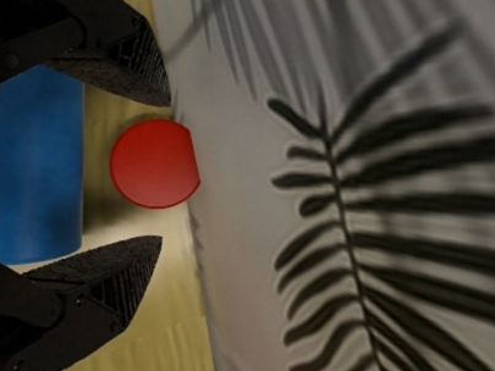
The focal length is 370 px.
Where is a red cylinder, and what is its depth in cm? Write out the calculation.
Pixel: (147, 159)
Opposite edges: (143, 121), (161, 208)
Span in pixels = sqrt((161 - 143)^2 + (208 - 121)^2) = 89 px
Physical span ≈ 5.3 cm
Distance = focal length * physical span / span in pixels = 370 * 5.3 / 89 = 22.0 cm
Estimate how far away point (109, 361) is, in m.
0.236
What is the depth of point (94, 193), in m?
0.236
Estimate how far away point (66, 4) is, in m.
0.106
